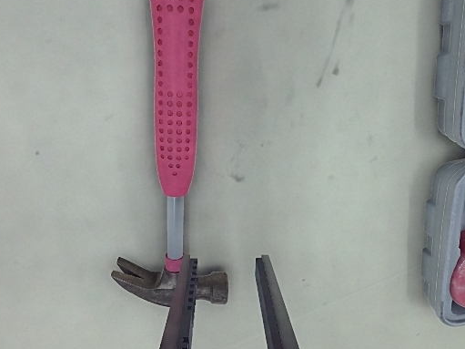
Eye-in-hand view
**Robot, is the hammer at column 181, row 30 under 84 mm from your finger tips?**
Nope.

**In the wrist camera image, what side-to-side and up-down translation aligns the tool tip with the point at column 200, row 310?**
17 mm left / 69 mm down.

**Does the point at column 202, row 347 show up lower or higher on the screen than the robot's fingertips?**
Lower.

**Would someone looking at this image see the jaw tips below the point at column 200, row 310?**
Nope.

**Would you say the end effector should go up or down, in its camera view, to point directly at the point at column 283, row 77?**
Up.

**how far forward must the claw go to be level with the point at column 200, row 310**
Approximately 38 mm.

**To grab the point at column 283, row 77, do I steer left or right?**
Right.

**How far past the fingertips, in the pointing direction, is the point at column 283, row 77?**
Approximately 42 mm.

